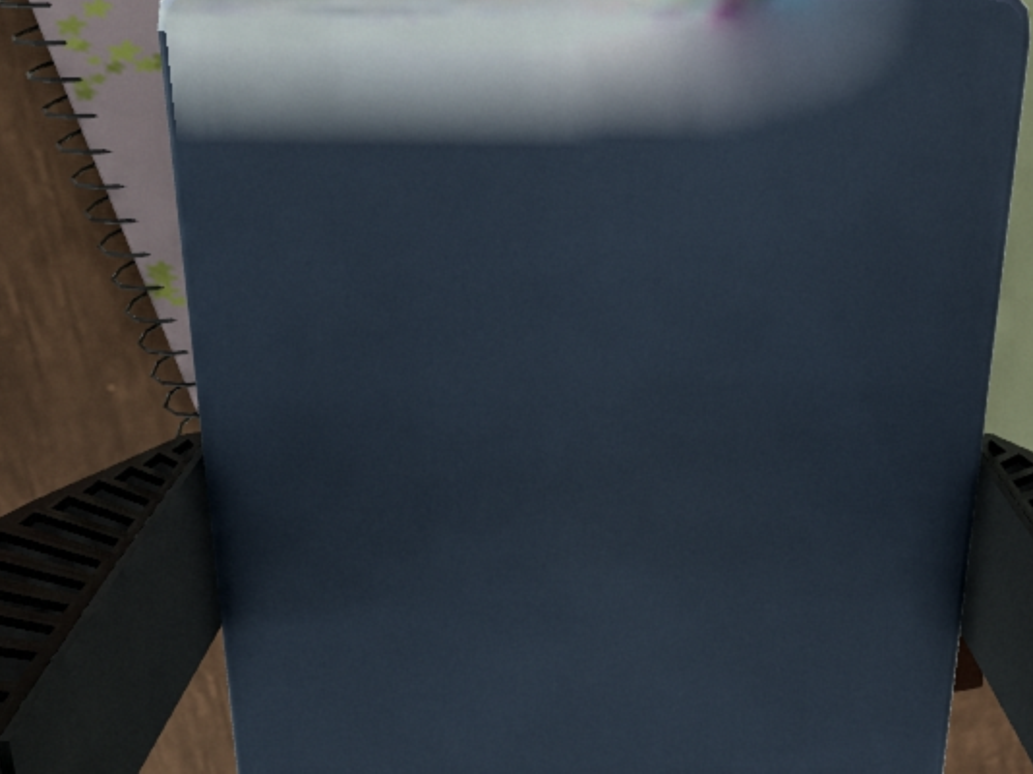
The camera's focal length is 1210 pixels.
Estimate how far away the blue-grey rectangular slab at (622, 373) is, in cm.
15.7
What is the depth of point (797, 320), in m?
0.15
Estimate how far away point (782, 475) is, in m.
0.16
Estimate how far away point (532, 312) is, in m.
0.15
